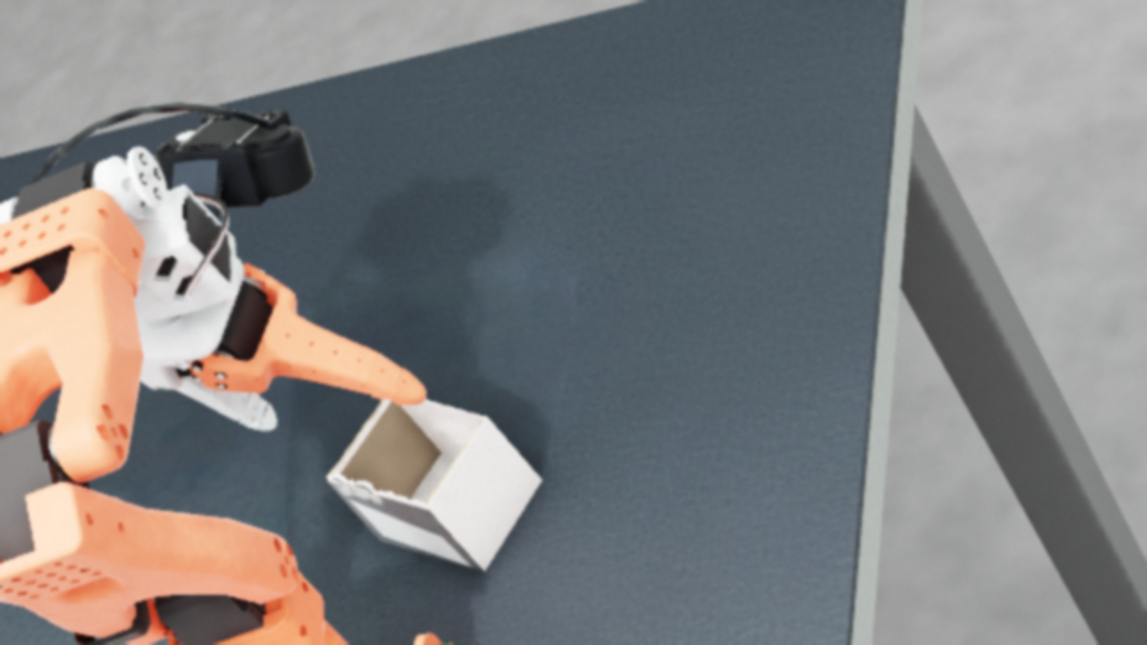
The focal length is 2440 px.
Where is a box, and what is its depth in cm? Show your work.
Location: (431, 454)
Opposite edges: (360, 432), (511, 528)
Size in the image = sqrt((511 - 360)^2 + (528 - 432)^2) = 179 px
True size: about 7.8 cm
Depth = focal length * true size / size in the image = 2440 * 7.8 / 179 = 106.3 cm
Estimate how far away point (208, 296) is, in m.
0.94
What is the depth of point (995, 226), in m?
2.05
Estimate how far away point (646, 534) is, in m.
1.01
